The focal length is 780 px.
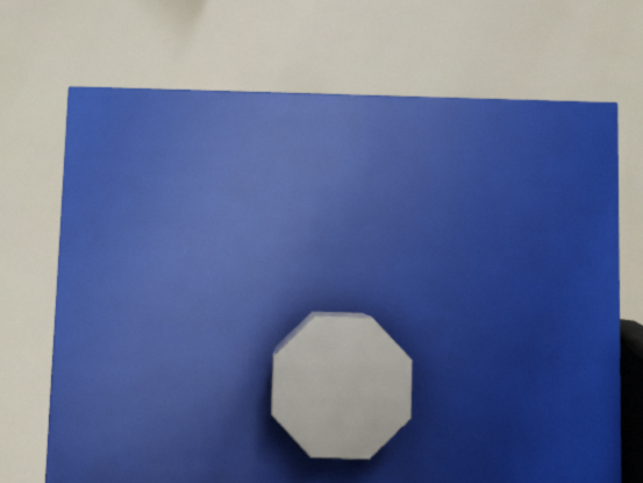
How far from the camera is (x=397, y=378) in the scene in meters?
0.101

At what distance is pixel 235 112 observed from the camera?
0.386 ft

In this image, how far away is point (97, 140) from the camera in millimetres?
117

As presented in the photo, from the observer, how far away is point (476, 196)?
11.8cm

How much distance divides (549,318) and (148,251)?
6.0cm

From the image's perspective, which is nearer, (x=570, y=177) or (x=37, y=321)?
(x=570, y=177)

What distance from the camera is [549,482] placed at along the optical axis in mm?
116

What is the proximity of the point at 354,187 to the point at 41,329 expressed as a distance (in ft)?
0.717

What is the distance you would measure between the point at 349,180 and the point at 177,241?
0.027 m

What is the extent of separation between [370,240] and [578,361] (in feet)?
0.116

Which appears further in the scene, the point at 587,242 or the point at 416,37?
the point at 416,37

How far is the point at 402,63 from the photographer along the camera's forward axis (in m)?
0.310

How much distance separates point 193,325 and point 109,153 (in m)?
0.029

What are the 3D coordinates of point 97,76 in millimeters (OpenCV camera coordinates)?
(-89, -66, 305)

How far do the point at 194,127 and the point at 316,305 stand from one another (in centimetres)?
3.3

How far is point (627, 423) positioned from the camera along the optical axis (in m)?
0.116

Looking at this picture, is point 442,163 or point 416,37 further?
point 416,37

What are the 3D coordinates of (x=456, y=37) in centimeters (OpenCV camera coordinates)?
(5.4, -8.1, 31.1)

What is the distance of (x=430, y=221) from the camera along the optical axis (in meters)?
0.118

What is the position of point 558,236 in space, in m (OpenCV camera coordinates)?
(0.035, -0.001, 0.118)

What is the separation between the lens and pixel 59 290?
115 millimetres
